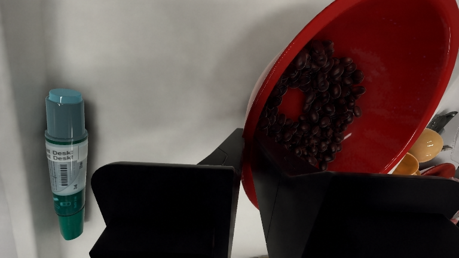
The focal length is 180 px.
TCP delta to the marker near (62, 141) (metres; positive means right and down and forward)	(-0.12, 0.01, 0.01)
